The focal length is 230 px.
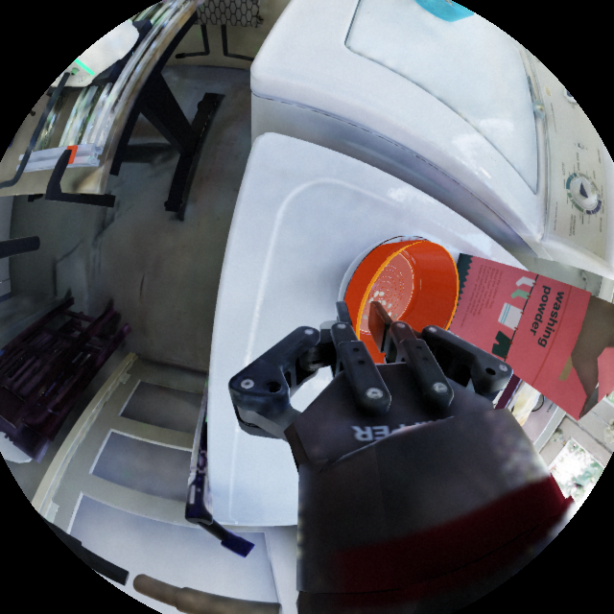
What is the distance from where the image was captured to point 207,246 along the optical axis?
3.332 feet

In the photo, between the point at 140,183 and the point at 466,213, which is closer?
the point at 466,213

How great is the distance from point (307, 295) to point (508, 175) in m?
0.387

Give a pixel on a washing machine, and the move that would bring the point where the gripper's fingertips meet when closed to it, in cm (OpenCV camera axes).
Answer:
(435, 82), offset (13.0, -30.0, -0.2)

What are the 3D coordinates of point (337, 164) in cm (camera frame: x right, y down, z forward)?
(2.8, -13.3, 18.9)

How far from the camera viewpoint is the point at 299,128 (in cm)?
25.0

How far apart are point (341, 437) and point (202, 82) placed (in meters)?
1.464

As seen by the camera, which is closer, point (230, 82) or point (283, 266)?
point (283, 266)

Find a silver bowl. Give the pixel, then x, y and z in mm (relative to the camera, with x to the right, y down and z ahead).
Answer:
(342, 295), at (27, -8, 178)

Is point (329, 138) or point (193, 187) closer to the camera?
point (329, 138)

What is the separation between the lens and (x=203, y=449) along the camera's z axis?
404 millimetres

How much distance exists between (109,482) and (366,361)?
36.11 inches

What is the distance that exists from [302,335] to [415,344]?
5.6cm

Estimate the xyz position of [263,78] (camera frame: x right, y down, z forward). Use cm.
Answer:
(-4.3, -22.4, 14.7)

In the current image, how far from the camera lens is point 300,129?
25.6cm

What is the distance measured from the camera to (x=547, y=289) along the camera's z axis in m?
0.133

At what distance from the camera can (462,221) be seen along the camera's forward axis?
0.237 metres

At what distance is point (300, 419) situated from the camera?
71mm

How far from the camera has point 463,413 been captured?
0.066 metres
